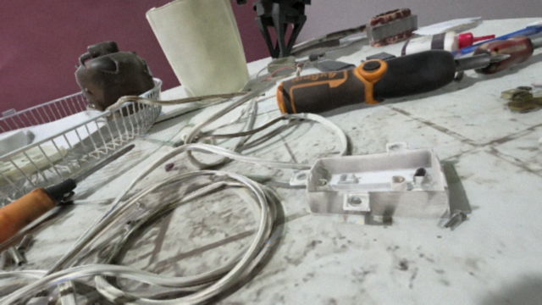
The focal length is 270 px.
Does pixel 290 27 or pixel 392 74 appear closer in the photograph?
pixel 392 74

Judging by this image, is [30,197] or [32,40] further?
[32,40]

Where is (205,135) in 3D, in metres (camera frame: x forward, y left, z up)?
(0.278, 0.067, 0.017)

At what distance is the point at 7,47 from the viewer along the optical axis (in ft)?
2.39

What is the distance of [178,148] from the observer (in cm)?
21.5

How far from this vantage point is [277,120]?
0.967 ft

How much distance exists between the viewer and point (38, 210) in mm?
262

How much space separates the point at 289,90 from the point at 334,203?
163 mm

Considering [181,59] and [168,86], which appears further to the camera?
[168,86]

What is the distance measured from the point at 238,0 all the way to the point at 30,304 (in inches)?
18.41

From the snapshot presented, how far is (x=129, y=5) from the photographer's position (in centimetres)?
93.9

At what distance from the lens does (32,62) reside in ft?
2.52

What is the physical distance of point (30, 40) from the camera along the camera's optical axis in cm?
76.0

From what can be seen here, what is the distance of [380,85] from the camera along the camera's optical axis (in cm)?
26.7

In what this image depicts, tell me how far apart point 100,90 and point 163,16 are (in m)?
0.15

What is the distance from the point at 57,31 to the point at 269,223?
97.4 centimetres

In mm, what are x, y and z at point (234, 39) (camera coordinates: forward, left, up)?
(487, 66, 201)
